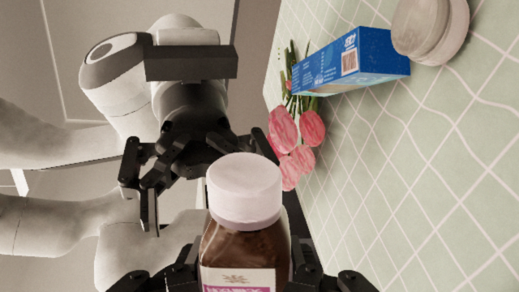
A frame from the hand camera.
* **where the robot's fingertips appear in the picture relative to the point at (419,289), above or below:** Above.
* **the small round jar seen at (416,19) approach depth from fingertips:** 119 mm.
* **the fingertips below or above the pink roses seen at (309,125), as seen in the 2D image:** Below.
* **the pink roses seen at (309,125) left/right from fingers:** Right: 85 mm.
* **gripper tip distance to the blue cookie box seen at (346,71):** 244 mm.
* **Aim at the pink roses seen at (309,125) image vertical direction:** Up.
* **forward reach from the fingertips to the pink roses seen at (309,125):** 331 mm.
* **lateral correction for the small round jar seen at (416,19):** Right.
